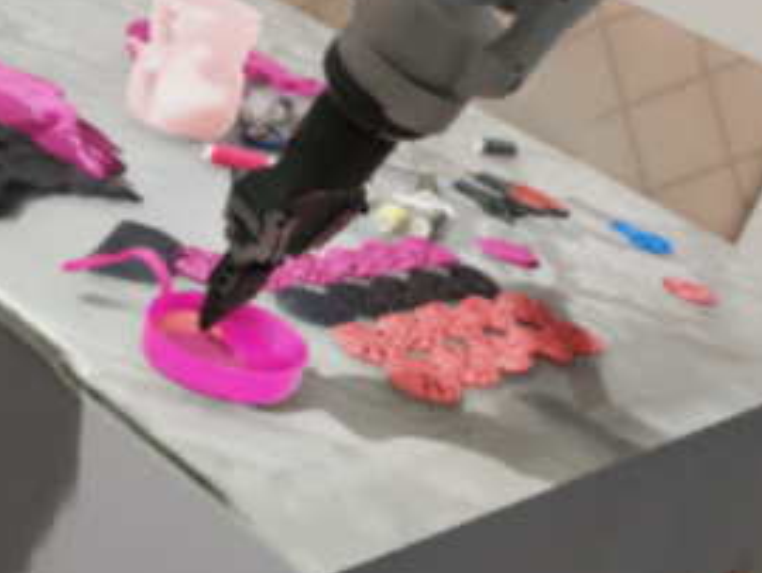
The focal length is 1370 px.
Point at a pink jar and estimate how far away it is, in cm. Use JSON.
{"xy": [207, 57], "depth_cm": 113.2}
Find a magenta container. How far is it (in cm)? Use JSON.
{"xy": [263, 382], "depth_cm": 77.2}
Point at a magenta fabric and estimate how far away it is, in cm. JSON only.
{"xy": [83, 148], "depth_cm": 99.3}
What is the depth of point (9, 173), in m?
0.929
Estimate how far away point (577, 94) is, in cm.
163.7
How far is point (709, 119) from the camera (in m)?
1.554
